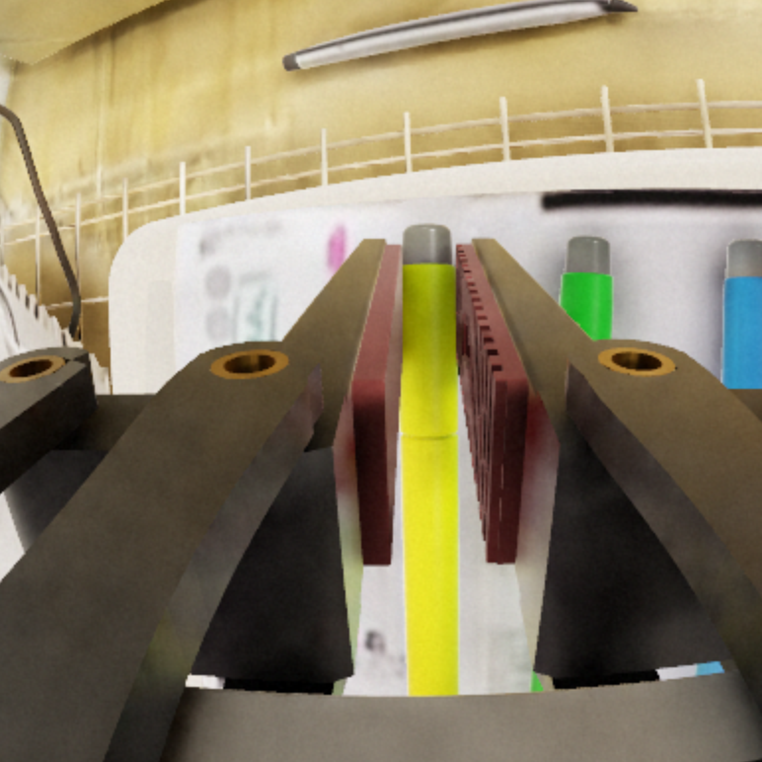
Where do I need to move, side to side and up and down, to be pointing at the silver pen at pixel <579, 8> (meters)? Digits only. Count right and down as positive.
0.056, -0.078
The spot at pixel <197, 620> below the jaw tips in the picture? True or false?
True.
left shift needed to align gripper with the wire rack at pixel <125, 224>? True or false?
True.
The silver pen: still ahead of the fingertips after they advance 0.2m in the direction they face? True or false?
False.
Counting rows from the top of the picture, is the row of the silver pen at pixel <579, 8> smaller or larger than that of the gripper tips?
Smaller.
